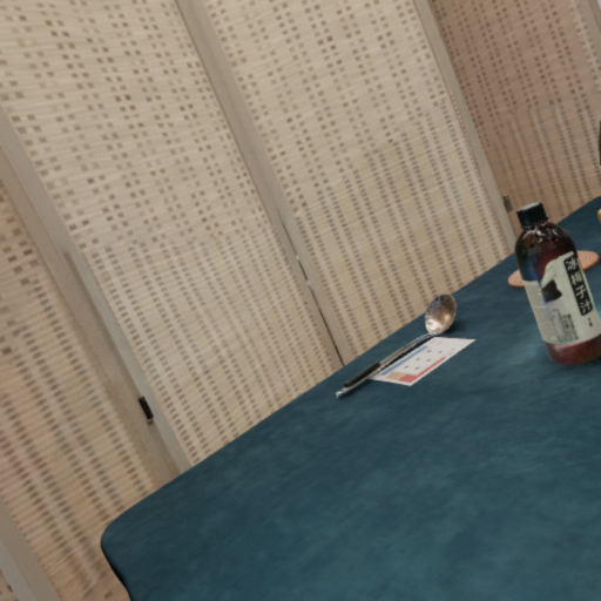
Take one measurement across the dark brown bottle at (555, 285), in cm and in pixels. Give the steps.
True span ~ 17.3 cm
Edges: (535, 223), (582, 363)
Apparent span = sqrt((582 - 535)**2 + (363 - 223)**2) = 148 px
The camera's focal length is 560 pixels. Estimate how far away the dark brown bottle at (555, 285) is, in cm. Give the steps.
Distance from the camera = focal length * true span / apparent span = 560 * 17.3 / 148 = 65.5 cm
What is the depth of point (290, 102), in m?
1.19
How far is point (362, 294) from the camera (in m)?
1.26
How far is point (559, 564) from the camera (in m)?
0.40
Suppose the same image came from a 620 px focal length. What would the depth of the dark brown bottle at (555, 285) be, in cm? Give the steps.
Distance from the camera = focal length * true span / apparent span = 620 * 17.3 / 148 = 72.5 cm
